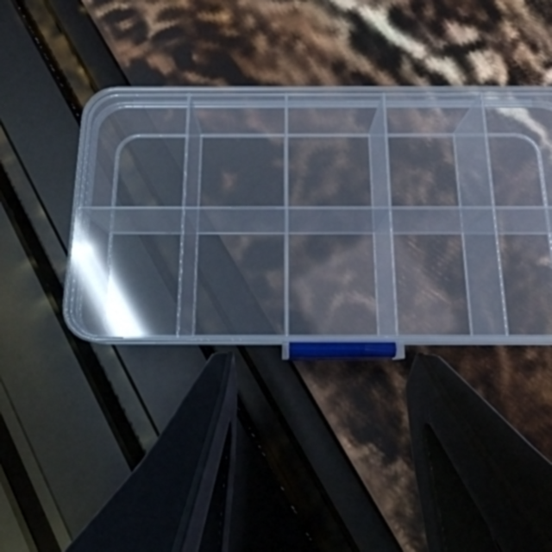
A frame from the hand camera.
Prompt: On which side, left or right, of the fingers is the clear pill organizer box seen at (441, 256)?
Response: right

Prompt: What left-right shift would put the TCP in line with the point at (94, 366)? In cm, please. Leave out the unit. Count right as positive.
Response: -6.2

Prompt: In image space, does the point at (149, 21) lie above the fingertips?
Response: yes

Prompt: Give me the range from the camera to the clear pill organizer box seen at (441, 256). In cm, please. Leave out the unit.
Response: 11.0

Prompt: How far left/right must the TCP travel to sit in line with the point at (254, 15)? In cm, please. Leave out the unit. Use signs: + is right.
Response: -1.8

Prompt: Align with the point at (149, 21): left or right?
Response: left

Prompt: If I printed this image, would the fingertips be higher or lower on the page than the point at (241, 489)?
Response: higher

